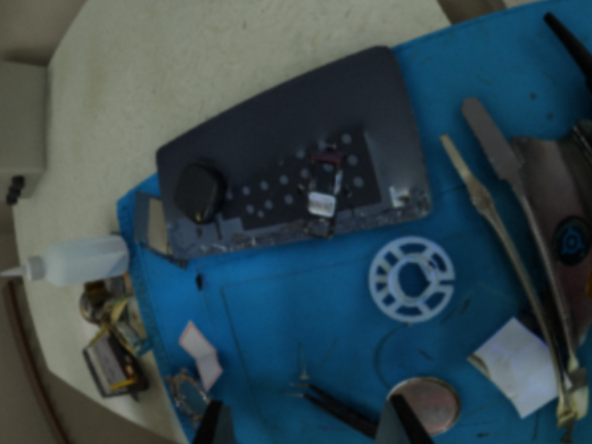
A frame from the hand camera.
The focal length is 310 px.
Prompt: Looking at this wrist-camera photo, should the end effector go up or down to be pointed right at the white plastic movement ring at pixel x=433, y=274?
Response: up

Prompt: My fingers need to get to the translucent plastic bottle at pixel x=72, y=261. Left or right, up or down, forward or back, by how much each?
Response: left 15.9 centimetres; up 3.1 centimetres; forward 10.2 centimetres

Prompt: What's the spacing between the jaw tips and the grey phone chassis at pixel x=371, y=118?
Response: about 12.4 centimetres

Prompt: What forward distance along the gripper's pointing direction separates the fingertips from the white plastic movement ring at pixel x=433, y=274?
Response: about 3.1 centimetres

Prompt: How far would the fingers have to move in a straight line to touch point x=470, y=403?
Response: about 8.4 centimetres

Prompt: I need to know whether point x=355, y=93 is less than 20 centimetres from the hand's fingertips. Reply YES or NO.
Response: YES

Prompt: The distance from the gripper fingertips to point x=182, y=355 is what?
Response: about 15.2 centimetres

